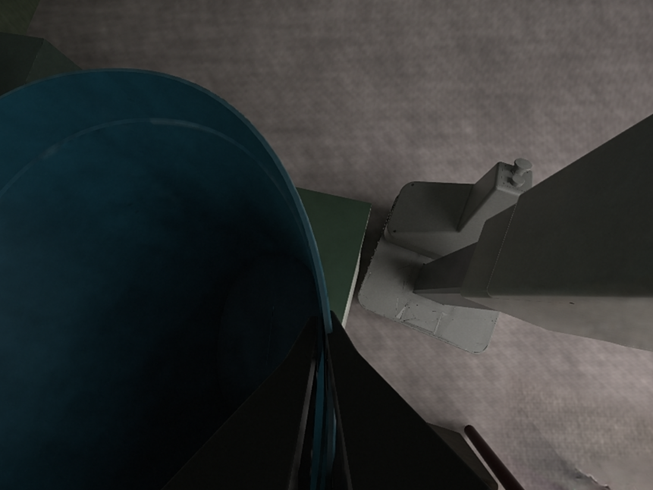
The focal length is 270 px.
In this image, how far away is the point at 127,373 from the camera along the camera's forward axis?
0.24 m

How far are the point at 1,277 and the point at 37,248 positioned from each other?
2.3 centimetres

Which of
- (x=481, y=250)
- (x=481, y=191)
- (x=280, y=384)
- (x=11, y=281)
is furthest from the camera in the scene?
(x=481, y=191)

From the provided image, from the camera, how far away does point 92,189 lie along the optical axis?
176 mm

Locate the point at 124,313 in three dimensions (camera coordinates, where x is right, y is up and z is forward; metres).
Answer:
(-0.176, -0.060, 0.233)

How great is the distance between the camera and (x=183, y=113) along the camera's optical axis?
13.4 centimetres

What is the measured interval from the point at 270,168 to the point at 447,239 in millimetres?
854

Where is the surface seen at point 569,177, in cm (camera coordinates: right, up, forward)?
(25.6, 7.0, 29.3)

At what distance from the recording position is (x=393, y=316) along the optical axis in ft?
3.37

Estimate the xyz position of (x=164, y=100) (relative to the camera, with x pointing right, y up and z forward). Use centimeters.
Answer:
(-7.5, 6.6, 12.9)

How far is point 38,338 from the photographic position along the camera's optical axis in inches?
7.03

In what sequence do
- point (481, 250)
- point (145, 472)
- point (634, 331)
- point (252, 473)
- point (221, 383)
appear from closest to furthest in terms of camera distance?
point (252, 473) < point (145, 472) < point (634, 331) < point (221, 383) < point (481, 250)

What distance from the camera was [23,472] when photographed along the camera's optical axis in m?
0.16

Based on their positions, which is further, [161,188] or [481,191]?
[481,191]

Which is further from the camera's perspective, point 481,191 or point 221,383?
point 481,191

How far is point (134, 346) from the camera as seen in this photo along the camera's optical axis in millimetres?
244

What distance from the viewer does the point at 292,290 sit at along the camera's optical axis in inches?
14.07

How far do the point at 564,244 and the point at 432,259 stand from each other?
32.16 inches

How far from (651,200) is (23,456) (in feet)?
1.46

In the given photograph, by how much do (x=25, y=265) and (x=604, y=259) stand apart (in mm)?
397

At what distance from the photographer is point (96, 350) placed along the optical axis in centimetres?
21.4

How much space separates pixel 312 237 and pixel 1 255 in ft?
0.64

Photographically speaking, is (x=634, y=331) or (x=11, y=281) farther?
(x=634, y=331)
